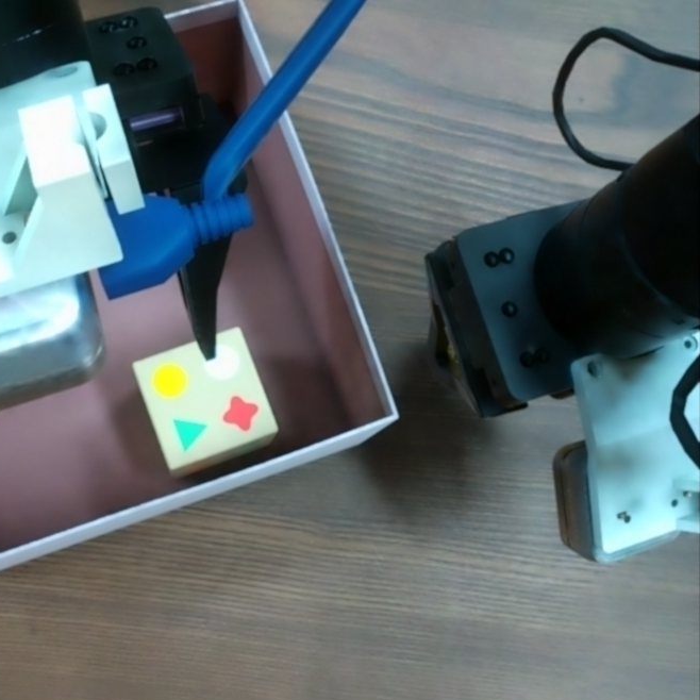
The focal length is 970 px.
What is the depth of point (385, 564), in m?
0.466
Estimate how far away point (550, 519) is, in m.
0.477
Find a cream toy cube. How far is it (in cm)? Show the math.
Position in the image: (201, 415)
Edges: (185, 344), (227, 459)
Size in the image = sqrt((227 - 185)^2 + (459 - 344)^2) = 122 px
Physical size: about 5.7 cm
Depth = focal length * physical size / size in the image = 970 * 5.7 / 122 = 45.3 cm
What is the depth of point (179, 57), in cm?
24.5
